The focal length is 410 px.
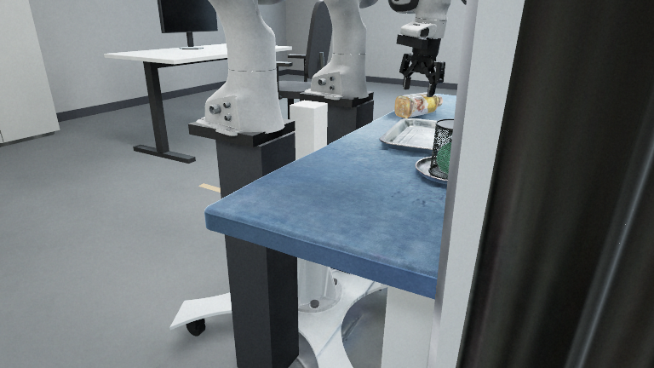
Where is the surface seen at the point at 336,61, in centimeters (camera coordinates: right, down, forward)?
(3.2, -39.9, 134.0)

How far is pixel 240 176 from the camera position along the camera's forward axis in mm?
1003

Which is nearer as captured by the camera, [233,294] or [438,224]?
[438,224]

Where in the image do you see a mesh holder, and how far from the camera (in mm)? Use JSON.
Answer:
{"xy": [446, 124], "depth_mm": 745}

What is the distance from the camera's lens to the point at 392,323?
0.667 metres

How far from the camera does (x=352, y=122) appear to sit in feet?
4.482

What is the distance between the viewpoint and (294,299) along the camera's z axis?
1.231 metres

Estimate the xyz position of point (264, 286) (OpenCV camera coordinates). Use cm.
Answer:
(-16.7, 27.4, 109.5)

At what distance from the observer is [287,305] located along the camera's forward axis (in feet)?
3.941

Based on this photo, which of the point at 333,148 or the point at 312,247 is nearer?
the point at 312,247

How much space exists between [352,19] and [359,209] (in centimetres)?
83.6

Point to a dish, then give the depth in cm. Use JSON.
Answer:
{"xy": [420, 167], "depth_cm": 80.2}

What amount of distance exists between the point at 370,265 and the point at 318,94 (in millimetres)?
961

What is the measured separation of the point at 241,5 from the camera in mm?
840

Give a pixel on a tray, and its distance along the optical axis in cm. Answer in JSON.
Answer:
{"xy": [401, 137], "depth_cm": 101.0}

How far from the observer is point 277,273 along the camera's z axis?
1114mm

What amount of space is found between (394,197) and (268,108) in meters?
0.418

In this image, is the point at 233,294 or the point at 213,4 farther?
the point at 233,294

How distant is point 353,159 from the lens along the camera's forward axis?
85.5 cm

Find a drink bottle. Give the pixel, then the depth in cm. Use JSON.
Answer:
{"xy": [430, 104], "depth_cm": 123.1}

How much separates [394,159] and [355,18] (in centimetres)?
61.8
